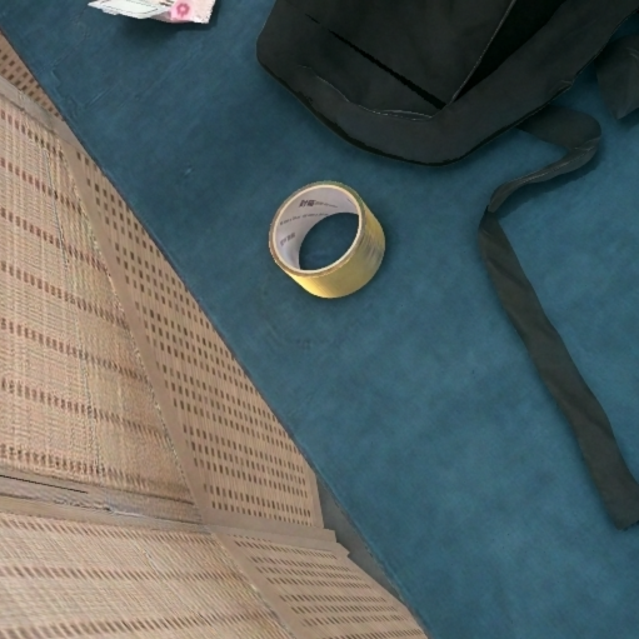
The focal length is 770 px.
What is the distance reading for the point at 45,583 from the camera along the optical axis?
0.601 meters

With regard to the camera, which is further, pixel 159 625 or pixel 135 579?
pixel 135 579

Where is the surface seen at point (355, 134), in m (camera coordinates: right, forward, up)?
(0.032, 0.689, 0.166)

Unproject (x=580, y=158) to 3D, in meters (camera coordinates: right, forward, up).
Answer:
(0.209, 0.616, 0.129)

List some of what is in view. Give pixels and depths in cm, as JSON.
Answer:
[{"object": "black backpack", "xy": [392, 83], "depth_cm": 71.4}, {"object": "yellow tape roll", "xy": [308, 198], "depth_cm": 68.0}]

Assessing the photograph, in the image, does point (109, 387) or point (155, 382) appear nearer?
point (109, 387)

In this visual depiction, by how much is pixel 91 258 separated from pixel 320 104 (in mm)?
392

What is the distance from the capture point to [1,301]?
2.550 feet

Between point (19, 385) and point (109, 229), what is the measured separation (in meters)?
0.304

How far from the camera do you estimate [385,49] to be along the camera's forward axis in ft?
2.352

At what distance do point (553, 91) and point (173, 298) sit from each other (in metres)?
0.643

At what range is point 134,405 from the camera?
934mm

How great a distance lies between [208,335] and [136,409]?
25.7 centimetres

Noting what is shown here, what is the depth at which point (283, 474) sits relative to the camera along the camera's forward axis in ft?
4.180

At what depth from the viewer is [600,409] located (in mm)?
563

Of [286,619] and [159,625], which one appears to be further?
[286,619]

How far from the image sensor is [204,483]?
40.49 inches

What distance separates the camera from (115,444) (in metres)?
0.877
